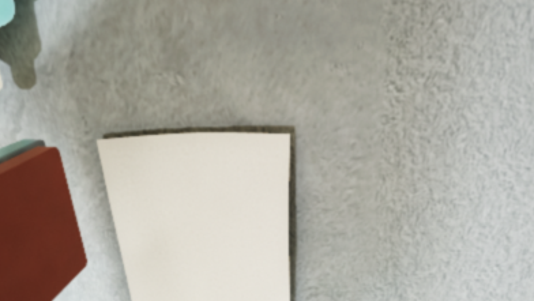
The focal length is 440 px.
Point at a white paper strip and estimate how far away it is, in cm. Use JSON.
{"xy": [214, 211], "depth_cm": 17.9}
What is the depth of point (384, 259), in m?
0.19
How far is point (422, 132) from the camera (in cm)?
16.7
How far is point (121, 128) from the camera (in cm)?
17.0
